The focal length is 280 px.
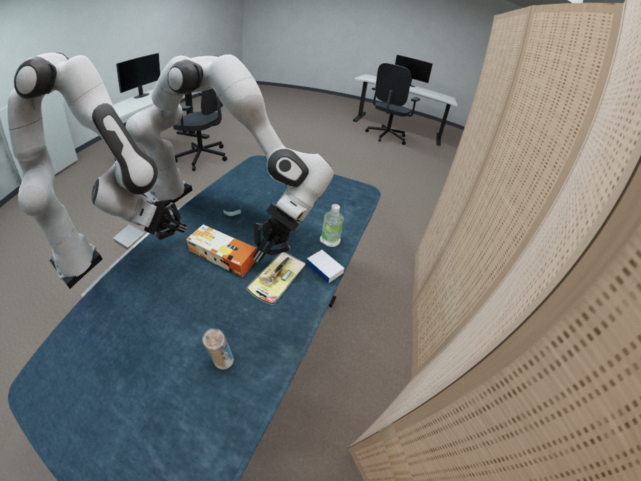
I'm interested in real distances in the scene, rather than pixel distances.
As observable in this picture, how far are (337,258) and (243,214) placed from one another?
0.403 metres

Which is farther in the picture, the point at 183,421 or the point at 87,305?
the point at 87,305

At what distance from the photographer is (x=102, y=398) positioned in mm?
462

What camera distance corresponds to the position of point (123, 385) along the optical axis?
505 millimetres

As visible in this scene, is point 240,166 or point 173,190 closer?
point 173,190

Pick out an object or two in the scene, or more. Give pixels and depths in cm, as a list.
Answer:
- clear plastic bottle (330, 238): 91.9 cm
- clear plastic jar (225, 357): 56.0 cm
- box (223, 250): 81.8 cm
- razor (268, 284): 79.2 cm

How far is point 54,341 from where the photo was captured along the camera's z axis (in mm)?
523

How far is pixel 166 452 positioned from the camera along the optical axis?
0.416 m

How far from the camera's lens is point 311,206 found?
2.503 feet

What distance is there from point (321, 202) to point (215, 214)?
0.430 metres

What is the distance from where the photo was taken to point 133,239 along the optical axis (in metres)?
0.928

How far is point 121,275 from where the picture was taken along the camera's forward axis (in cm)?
74.8

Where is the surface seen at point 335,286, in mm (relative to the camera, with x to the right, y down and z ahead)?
(44, 138, 827)

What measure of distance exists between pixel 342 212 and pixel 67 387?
1124 millimetres

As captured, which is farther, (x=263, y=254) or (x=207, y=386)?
(x=263, y=254)

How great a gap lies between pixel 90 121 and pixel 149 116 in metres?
0.366

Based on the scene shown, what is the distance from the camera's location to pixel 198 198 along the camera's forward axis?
109.1cm

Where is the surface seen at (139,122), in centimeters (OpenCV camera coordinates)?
(-62.0, -40.5, 75.8)
